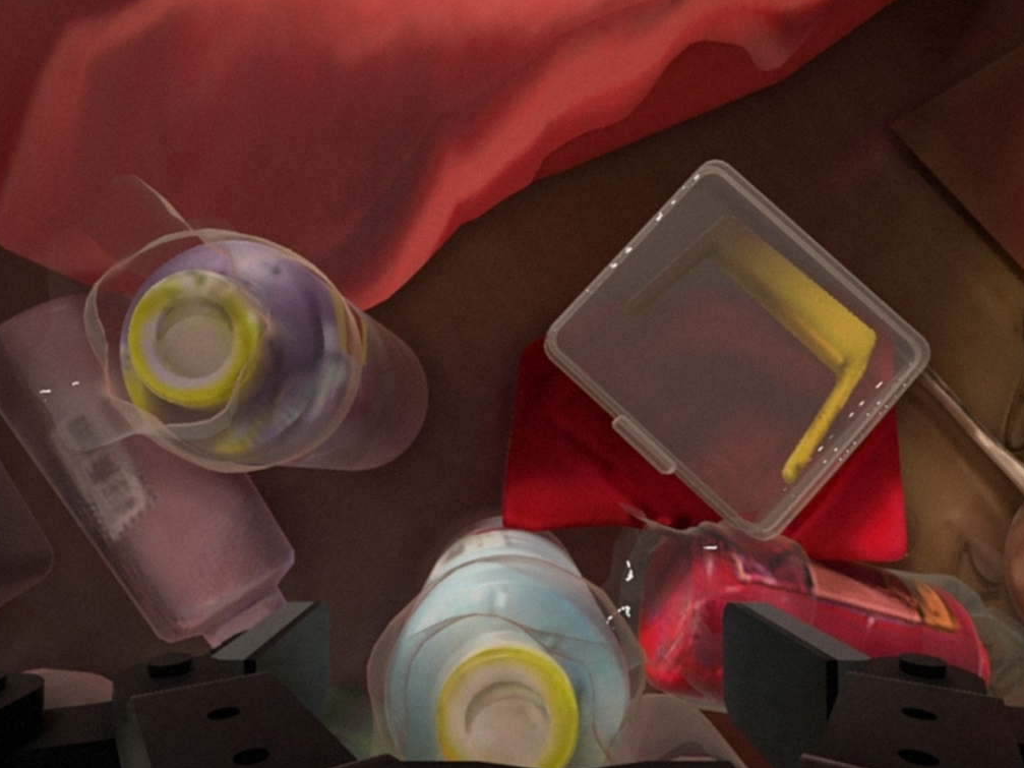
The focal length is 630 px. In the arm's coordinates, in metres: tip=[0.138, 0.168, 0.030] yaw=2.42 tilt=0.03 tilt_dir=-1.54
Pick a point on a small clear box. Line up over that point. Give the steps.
Small clear box: at (670, 332)
Where the gripper would land: (516, 565)
Error right in the image ≈ 0.044 m
Error up in the image ≈ 0.075 m
Image right, in the arm's axes = (cos(yaw), sin(yaw)) = (cos(2.42), sin(2.42)) = (-0.751, 0.661)
Image up, in the arm's axes = (-sin(yaw), cos(yaw)) = (-0.661, -0.751)
Move = error right × image right + error up × image up = 0.044 × (-0.751, 0.661) + 0.075 × (-0.661, -0.751) = (-0.083, -0.027) m
Goal = tip + move = (0.138, 0.168) + (-0.083, -0.027) = (0.055, 0.141) m
Length of the move = √((-0.083)² + (-0.027)²) = 0.087 m
Lined up before the move (within 0.02 m)? 0.087 ≥ 0.02, so no
